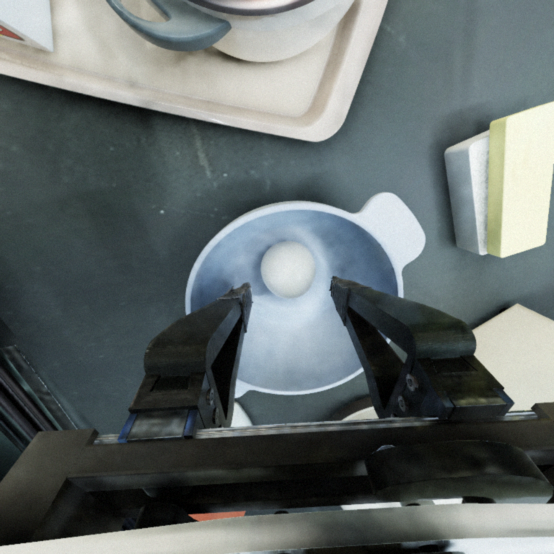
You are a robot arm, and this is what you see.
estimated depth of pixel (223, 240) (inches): 5.4
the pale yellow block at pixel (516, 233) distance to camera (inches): 5.3
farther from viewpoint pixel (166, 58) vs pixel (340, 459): pixel (166, 58)
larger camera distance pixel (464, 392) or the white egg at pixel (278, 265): white egg at pixel (278, 265)
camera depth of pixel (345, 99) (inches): 5.0
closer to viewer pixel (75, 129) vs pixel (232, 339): pixel (232, 339)
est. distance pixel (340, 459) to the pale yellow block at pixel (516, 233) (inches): 6.4
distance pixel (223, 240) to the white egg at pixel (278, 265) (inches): 1.4
